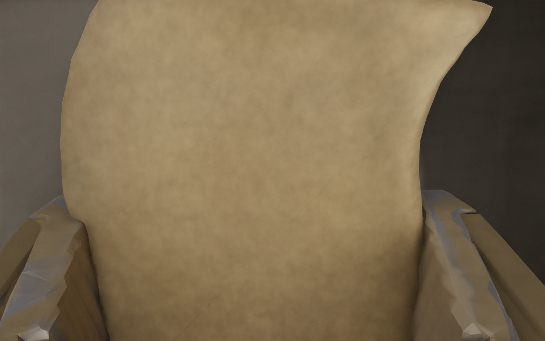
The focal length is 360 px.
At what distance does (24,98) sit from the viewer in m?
0.15

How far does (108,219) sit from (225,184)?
0.079 feet

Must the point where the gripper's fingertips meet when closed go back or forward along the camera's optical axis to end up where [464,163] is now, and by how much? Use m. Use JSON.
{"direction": "forward", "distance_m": 0.062}

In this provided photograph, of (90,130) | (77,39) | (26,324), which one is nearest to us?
(26,324)

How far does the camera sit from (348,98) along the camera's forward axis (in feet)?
0.22

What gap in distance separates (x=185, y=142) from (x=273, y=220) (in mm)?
22

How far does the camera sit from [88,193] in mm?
71

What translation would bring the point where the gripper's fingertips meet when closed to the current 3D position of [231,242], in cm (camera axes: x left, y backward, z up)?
(0.4, 2.4, -0.4)

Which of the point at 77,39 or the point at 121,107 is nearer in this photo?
the point at 121,107

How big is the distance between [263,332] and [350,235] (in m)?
0.03

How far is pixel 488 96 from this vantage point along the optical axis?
0.15 metres

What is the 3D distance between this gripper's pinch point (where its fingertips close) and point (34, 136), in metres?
0.11

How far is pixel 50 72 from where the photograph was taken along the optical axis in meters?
0.15

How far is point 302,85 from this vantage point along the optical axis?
0.07m

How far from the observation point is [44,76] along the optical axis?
14.9 cm

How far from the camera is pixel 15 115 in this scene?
0.15m

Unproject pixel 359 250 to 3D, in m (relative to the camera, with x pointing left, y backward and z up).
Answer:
(-0.017, -0.070, -0.015)

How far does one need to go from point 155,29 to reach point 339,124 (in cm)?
3.8

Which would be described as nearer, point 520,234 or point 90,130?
point 90,130

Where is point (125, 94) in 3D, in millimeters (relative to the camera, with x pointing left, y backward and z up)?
(27, -68, 14)

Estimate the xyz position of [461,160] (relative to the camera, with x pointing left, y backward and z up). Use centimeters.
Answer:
(-8.2, -15.7, 0.4)

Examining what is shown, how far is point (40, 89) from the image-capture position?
14.9cm

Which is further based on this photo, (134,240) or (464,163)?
(464,163)

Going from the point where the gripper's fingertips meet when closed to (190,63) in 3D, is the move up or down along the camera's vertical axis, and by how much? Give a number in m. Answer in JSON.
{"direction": "up", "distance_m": 0.030}

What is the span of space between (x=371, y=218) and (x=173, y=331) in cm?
4.6

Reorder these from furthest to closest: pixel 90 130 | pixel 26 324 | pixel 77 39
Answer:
pixel 77 39
pixel 90 130
pixel 26 324
